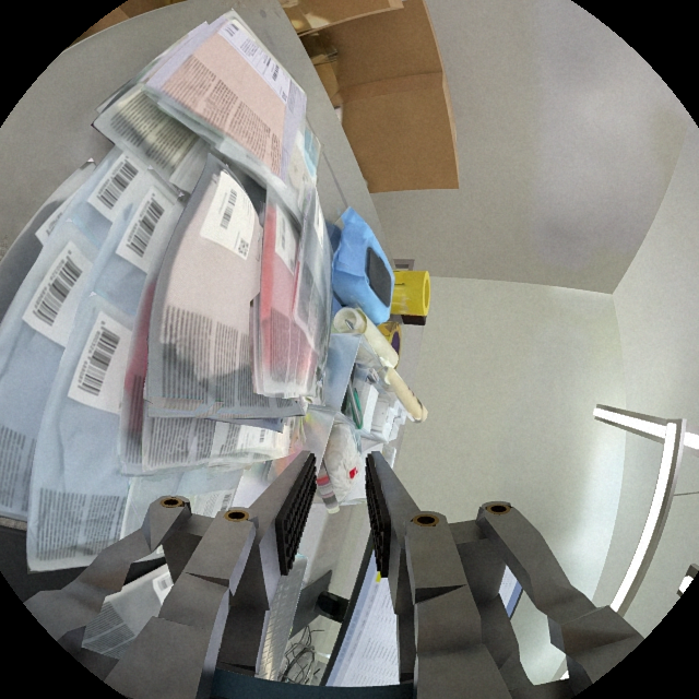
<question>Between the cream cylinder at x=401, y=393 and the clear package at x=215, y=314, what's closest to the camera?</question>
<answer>The clear package</answer>
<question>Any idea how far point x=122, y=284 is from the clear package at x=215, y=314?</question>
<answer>6.2 centimeters</answer>
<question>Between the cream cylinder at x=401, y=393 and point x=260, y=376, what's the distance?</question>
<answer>31.8 centimeters</answer>
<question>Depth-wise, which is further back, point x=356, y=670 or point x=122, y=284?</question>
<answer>Point x=356, y=670</answer>
